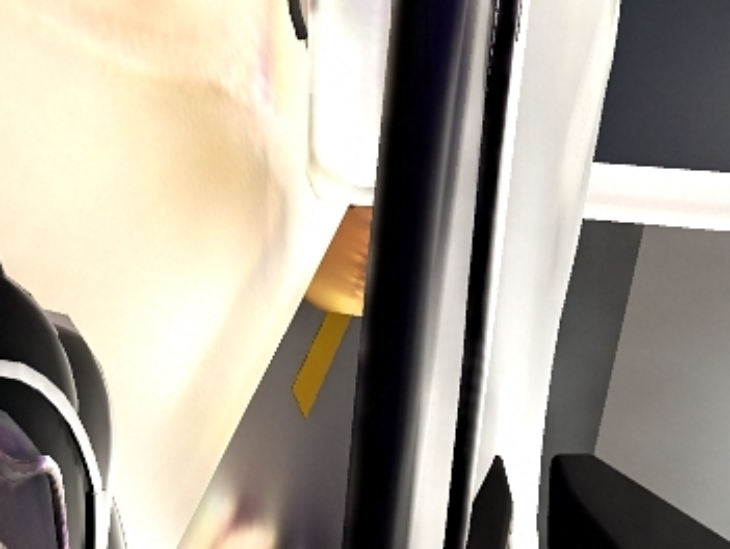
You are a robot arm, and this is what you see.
Q1. I want to know how far the fabric panel seen at (487, 315) is from the camera. In centimetres, please.
A1. 7.2

Q2. I need to know: is the spot at pixel (668, 19) over 20 cm from the camera?
A2. Yep.

Q3. How much is the distance from the spot at pixel (84, 398) to the fabric panel seen at (487, 315), in centimetres?
A3. 30.6

Q4. Is the spot at pixel (84, 398) at less than 80 cm from the camera?
A4. Yep.

Q5. please estimate depth for the spot at pixel (575, 48)
In centimetres, please.
A5. 14.5

Q6. What's the range from the camera to the spot at pixel (475, 159), in centimetres?
A6. 6.7

